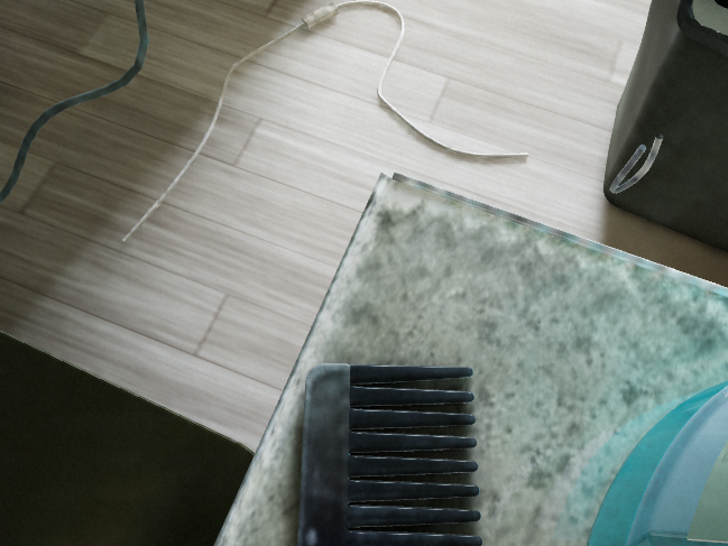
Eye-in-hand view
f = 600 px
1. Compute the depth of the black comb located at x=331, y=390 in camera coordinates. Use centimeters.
~21.3 centimeters.
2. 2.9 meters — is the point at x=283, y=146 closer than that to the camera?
Yes.
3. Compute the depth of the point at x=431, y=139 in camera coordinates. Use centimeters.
~122.8 centimeters.
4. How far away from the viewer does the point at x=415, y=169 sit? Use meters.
~1.209 meters.
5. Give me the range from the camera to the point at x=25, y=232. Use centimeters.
~115.9 centimeters.
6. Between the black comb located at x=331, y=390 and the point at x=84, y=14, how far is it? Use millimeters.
~1440 millimeters.
